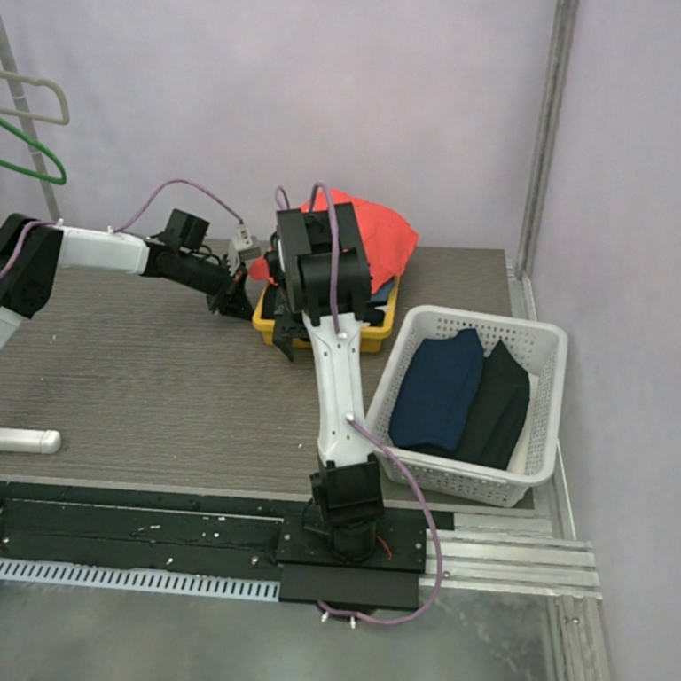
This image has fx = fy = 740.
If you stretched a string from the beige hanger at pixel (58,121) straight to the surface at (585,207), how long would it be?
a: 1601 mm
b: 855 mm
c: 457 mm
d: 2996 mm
b
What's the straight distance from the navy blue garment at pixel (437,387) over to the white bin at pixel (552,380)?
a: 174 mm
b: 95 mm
a
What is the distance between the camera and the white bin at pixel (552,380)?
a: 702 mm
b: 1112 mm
b
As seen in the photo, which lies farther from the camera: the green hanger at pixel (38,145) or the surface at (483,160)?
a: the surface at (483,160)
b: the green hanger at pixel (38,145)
a
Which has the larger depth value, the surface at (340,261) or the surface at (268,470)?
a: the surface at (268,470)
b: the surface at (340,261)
a
